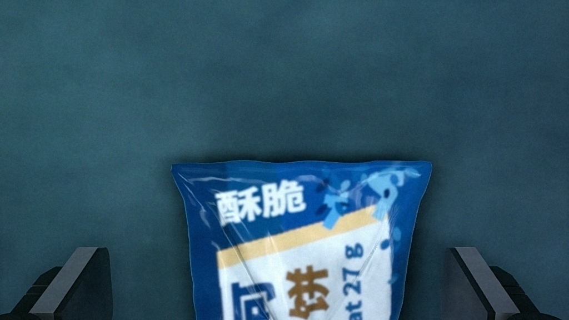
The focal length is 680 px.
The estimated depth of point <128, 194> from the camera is 18.8cm.
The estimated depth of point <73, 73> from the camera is 17.9cm.
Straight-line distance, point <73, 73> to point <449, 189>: 10.7cm.
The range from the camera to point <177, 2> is 17.4cm.
